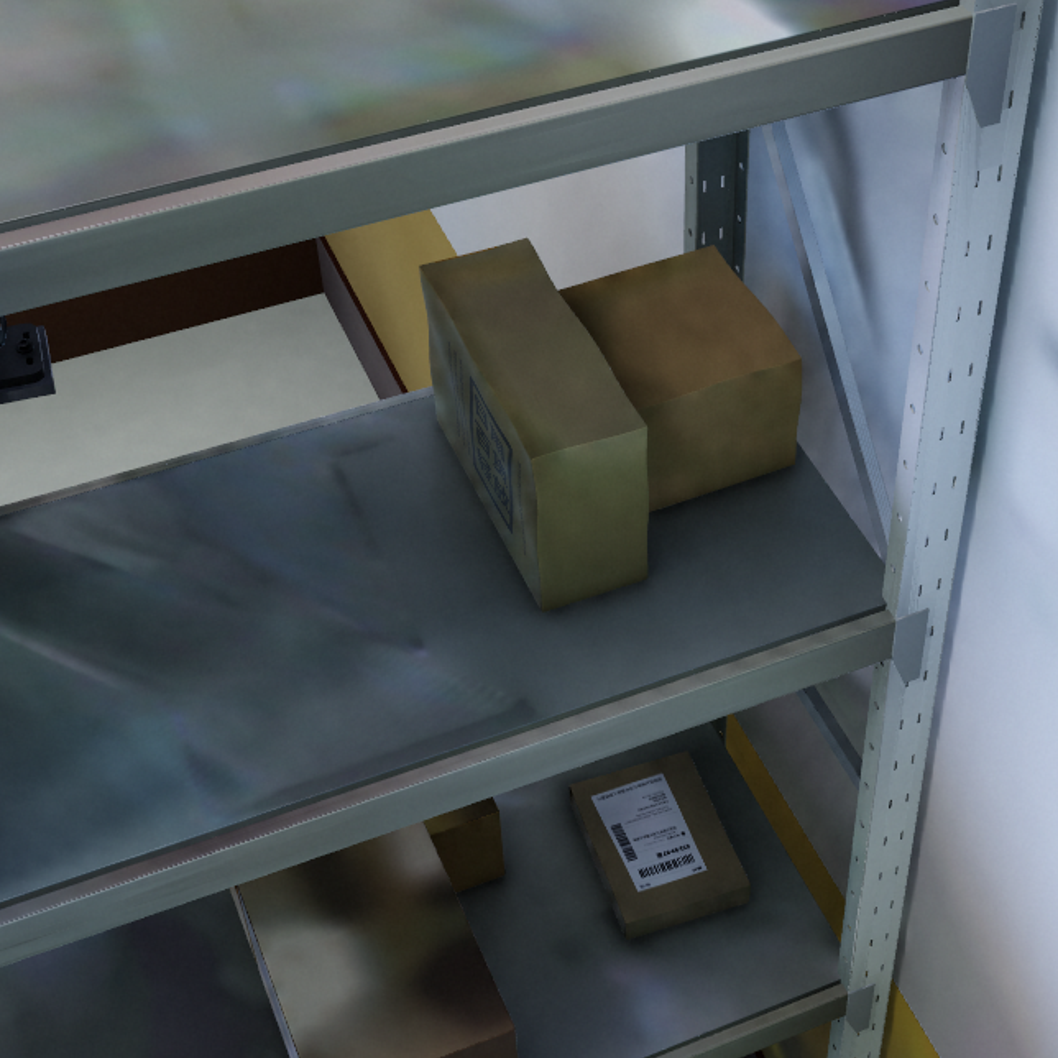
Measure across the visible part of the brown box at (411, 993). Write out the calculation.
Actual span: about 18.8 cm
Endpoints: (283, 1039), (487, 967)
Apparent span = sqrt((487 - 283)^2 + (1039 - 967)^2) = 216 px
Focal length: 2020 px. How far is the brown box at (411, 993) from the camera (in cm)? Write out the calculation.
Distance from the camera = focal length * actual span / apparent span = 2020 * 18.8 / 216 = 175.8 cm
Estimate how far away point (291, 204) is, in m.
1.075
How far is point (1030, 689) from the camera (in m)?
1.528
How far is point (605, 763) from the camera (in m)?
2.159
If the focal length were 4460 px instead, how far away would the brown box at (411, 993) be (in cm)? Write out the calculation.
Distance from the camera = focal length * actual span / apparent span = 4460 * 18.8 / 216 = 388.2 cm
